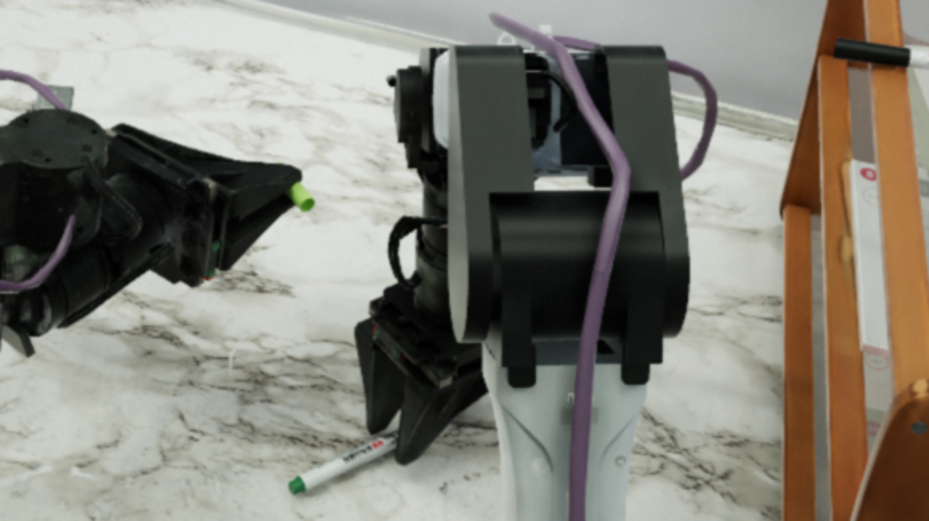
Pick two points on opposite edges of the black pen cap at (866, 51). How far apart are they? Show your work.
True size ≈ 4.2 cm
Edge pixels: (834, 47), (909, 58)
Size in pixels = √((909 − 834)² + (58 − 47)²) = 76 px
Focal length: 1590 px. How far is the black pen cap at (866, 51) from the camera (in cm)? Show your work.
Distance from the camera = focal length × true size / size in pixels = 1590 × 4.2 / 76 = 87.9 cm
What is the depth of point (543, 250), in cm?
63.2
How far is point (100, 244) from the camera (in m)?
0.929
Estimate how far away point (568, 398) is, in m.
0.638
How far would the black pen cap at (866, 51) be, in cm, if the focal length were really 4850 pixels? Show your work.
Distance from the camera = focal length × true size / size in pixels = 4850 × 4.2 / 76 = 268.0 cm
